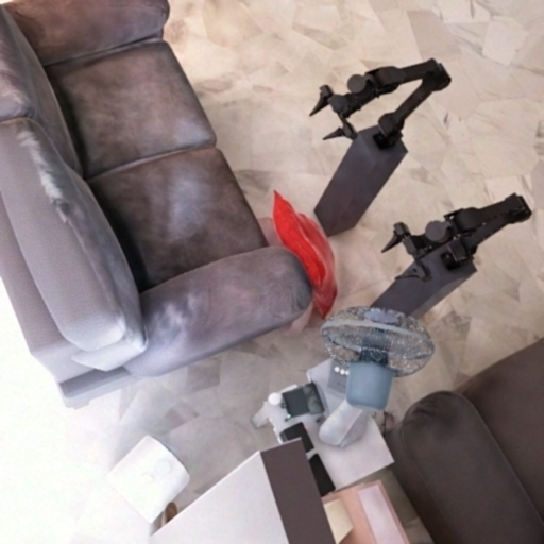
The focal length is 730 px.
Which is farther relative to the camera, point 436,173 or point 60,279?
point 436,173

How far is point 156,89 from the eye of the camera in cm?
274.1

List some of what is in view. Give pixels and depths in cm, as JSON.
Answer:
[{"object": "red pillow", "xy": [288, 226], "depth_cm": 260.2}]

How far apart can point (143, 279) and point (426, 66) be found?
114.2 centimetres

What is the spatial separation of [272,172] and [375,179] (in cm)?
63.7

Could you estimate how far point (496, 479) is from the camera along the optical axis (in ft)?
7.61

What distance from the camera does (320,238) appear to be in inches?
109.60

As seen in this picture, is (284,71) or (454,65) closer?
(284,71)

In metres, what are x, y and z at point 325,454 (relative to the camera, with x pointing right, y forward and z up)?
(0.184, 2.504, -0.625)

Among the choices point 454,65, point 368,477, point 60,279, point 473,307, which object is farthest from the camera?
point 454,65

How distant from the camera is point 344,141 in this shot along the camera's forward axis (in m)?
3.39

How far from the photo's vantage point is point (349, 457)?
2517 millimetres

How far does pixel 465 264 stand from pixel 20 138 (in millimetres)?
1443

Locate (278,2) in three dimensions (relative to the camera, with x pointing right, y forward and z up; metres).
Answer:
(0.034, 3.622, 1.337)

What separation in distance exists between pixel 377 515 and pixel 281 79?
2.04 metres

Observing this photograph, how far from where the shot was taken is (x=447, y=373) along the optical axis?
10.038 feet

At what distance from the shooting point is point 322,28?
361.8 centimetres

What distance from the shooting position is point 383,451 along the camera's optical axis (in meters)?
2.55
